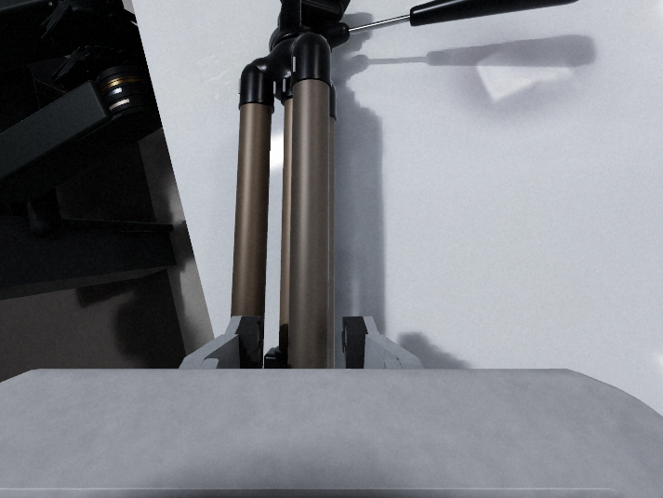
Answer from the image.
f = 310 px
Report the depth value at the spot at pixel (326, 441).
(A) 3.3 centimetres (B) 8.5 centimetres (C) 5.3 centimetres (D) 2.1 centimetres
Answer: (B) 8.5 centimetres
Which has more distance from the camera: the spot at pixel (588, 406) or the spot at pixel (359, 344)?
(A) the spot at pixel (359, 344) (B) the spot at pixel (588, 406)
Answer: (A) the spot at pixel (359, 344)
When you look at this photo, can you tell me which of the two, the spot at pixel (295, 322) or the spot at pixel (70, 247), is positioned farther away from the camera that took it?
(A) the spot at pixel (70, 247) (B) the spot at pixel (295, 322)
Answer: (A) the spot at pixel (70, 247)
How far from the camera would you say the spot at pixel (477, 435) is?
(A) 9.1 centimetres (B) 15.4 centimetres
Answer: (A) 9.1 centimetres
How far does the spot at pixel (565, 425) lie from the point of view of this shot?
(A) 9.6 centimetres (B) 17.5 centimetres
Answer: (A) 9.6 centimetres
